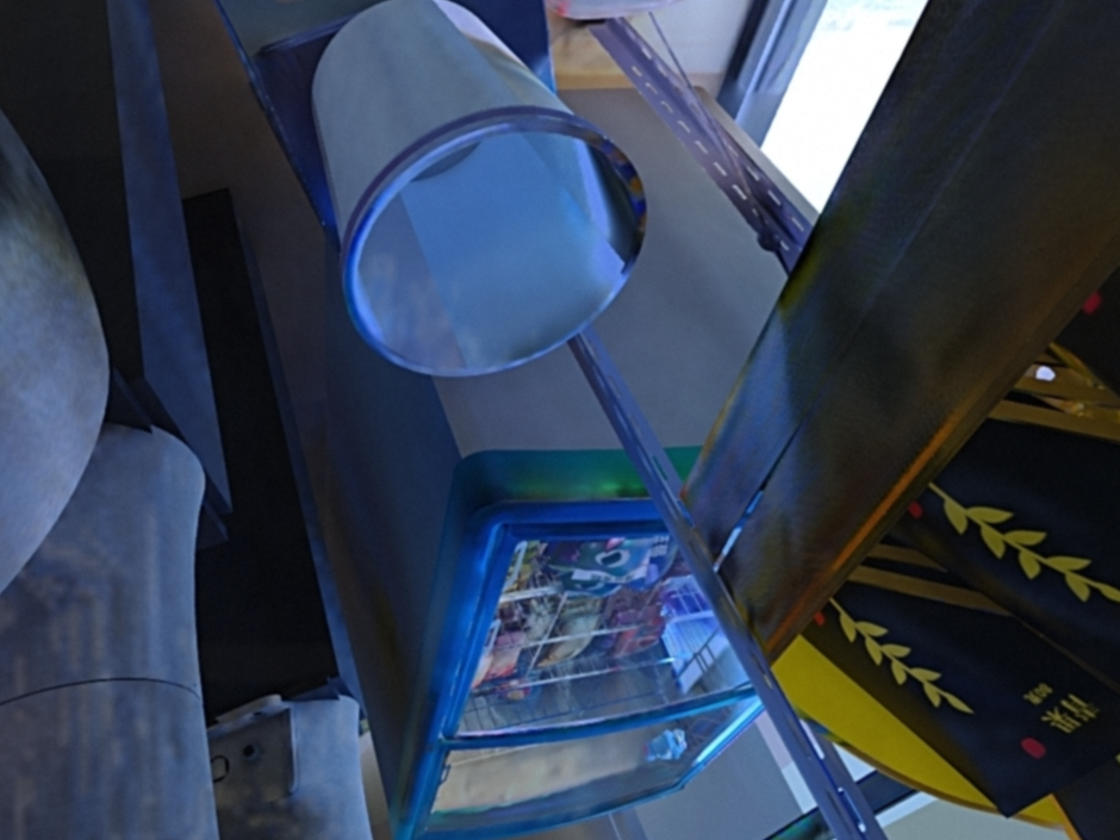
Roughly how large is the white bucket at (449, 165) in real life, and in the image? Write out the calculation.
Real size ≈ 30.5 cm
Opposite edges: (313, 82), (584, 327)
Apparent size = √((584 - 313)² + (327 - 82)²) = 365 px
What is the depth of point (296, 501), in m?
0.911
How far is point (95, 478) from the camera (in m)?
0.402
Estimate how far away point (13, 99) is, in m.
0.587
